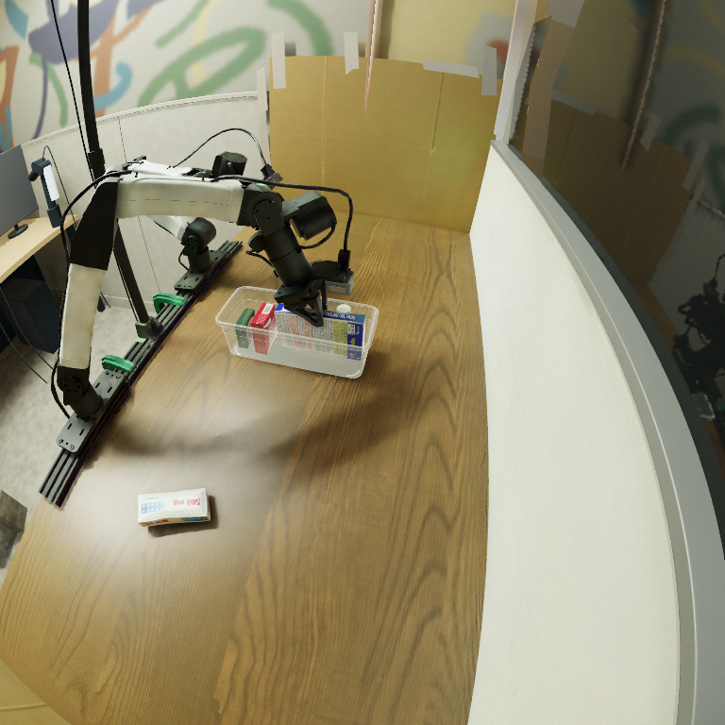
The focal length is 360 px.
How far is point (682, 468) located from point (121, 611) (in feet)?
2.288

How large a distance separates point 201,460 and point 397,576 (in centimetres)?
38.0

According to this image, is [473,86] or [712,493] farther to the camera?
[473,86]

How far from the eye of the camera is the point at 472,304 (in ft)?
3.064

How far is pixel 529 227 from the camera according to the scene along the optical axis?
583mm

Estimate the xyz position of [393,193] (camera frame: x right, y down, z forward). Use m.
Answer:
(0.112, -0.619, 1.200)

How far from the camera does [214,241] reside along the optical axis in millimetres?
1506

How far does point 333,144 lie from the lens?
1102 mm

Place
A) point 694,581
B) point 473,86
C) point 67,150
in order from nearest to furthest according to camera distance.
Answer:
point 694,581
point 473,86
point 67,150

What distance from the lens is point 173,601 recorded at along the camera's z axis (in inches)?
15.50

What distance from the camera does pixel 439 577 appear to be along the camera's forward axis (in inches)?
18.22

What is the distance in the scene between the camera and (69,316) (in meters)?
0.413

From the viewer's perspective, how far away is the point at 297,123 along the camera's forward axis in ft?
3.465

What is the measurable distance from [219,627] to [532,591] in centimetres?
42.0

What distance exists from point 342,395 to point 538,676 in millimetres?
571

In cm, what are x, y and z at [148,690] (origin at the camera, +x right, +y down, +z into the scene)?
(-30.5, 46.8, 28.6)

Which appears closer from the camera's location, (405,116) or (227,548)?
(227,548)
